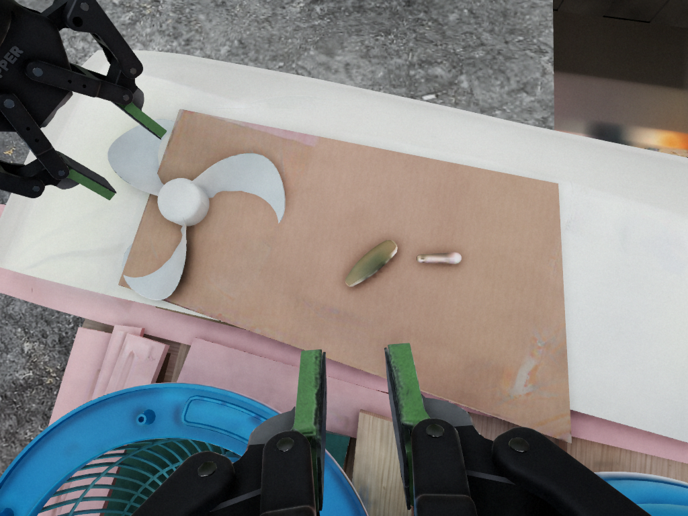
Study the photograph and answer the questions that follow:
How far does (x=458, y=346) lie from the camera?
39.8 centimetres

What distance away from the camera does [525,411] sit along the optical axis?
1.267ft

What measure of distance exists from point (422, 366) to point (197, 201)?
248 millimetres

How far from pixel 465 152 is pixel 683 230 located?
19.7 cm

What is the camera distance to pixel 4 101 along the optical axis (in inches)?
10.74

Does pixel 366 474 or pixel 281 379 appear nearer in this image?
pixel 366 474

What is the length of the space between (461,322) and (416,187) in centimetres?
12.7

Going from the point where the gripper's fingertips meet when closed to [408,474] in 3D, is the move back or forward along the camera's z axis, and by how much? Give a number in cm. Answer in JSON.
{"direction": "back", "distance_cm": 4.4}

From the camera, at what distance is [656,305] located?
38.9cm

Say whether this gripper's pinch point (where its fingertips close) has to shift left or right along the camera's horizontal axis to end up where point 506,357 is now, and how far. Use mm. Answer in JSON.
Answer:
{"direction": "right", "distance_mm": 135}

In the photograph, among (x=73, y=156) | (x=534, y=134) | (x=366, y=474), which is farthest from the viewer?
(x=73, y=156)

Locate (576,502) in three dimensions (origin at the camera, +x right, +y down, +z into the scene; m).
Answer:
(0.047, 0.049, 0.092)

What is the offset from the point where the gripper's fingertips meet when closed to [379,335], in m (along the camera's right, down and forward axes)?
(0.027, 0.028, 0.246)

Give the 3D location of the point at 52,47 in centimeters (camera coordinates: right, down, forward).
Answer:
(-17.9, -12.9, 28.1)

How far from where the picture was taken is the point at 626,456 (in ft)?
1.32

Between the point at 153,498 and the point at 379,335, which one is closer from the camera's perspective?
the point at 153,498

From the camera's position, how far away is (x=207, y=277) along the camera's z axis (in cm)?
42.6

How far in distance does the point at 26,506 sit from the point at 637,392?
18.55 inches

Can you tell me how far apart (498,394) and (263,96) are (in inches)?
13.86

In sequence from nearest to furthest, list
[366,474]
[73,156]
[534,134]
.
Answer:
1. [366,474]
2. [534,134]
3. [73,156]

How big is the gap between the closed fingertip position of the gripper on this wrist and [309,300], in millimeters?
258

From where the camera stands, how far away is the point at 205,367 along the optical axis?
439 mm

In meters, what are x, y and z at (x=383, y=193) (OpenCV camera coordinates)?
(0.036, -0.059, 0.420)

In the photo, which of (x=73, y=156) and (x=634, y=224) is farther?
(x=73, y=156)

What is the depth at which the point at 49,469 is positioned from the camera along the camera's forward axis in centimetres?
31.7

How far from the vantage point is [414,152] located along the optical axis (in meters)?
0.43

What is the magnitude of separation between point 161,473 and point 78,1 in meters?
0.36
